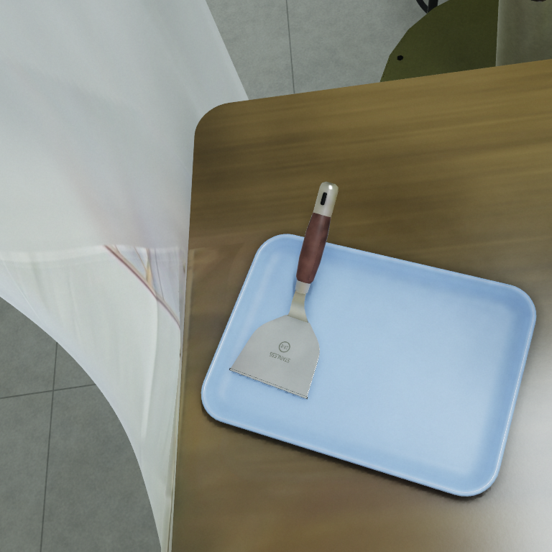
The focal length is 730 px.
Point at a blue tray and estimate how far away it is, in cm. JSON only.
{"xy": [436, 415], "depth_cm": 73.0}
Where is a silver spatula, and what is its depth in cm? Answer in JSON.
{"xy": [284, 364], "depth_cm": 77.3}
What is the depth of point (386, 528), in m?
0.695
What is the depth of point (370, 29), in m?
1.923
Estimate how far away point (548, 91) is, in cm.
87.3
